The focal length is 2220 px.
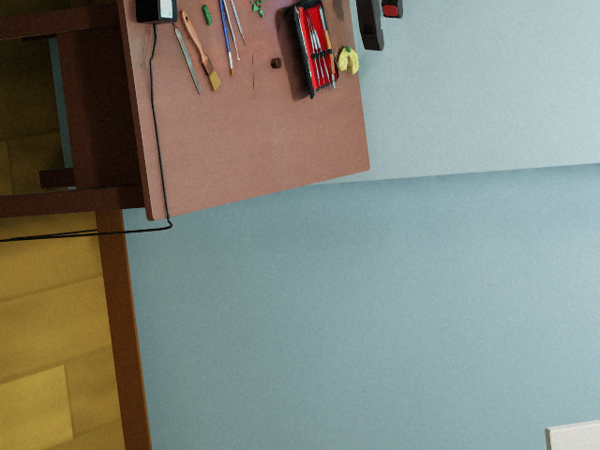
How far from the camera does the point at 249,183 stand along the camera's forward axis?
466.6 cm

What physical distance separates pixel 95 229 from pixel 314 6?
1051 millimetres

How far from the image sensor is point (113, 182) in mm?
4465

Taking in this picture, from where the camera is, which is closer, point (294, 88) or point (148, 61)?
point (148, 61)

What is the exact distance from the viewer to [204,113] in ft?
14.88

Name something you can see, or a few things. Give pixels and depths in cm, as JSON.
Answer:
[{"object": "red zippered tool case", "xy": [314, 11], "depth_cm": 492.5}, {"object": "wooden handled brush", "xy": [214, 82], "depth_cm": 455.5}]

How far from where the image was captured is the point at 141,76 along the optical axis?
171.27 inches

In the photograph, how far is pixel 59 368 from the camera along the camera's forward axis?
5505 mm

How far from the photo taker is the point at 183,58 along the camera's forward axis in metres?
4.48

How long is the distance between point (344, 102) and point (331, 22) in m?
0.18

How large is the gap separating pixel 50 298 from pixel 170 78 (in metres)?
1.21

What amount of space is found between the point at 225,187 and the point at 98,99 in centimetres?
33.1

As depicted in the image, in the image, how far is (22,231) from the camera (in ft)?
17.76

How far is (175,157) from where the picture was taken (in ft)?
14.56

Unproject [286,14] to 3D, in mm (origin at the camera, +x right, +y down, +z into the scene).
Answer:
(-30, -458, 4831)

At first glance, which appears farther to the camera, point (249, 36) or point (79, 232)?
point (79, 232)

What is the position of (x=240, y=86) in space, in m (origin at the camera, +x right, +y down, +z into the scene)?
(-0.125, -0.290, 4.656)
